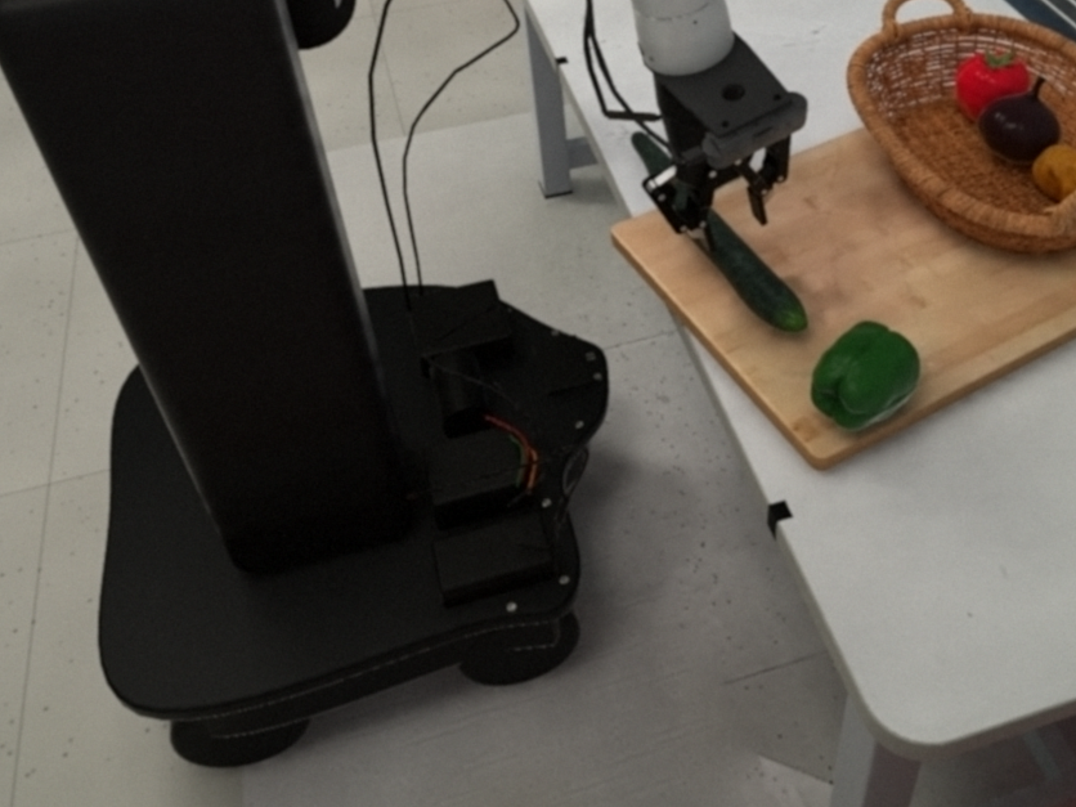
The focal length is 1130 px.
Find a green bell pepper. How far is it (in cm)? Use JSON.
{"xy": [868, 350], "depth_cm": 92.4}
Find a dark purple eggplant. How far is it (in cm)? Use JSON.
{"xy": [1022, 119], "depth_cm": 116.5}
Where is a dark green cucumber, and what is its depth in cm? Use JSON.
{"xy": [748, 282], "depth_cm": 104.5}
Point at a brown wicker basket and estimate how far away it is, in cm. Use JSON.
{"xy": [944, 194], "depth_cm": 106.7}
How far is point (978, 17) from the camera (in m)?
1.290
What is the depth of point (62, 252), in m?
1.988
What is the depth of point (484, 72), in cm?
239.7
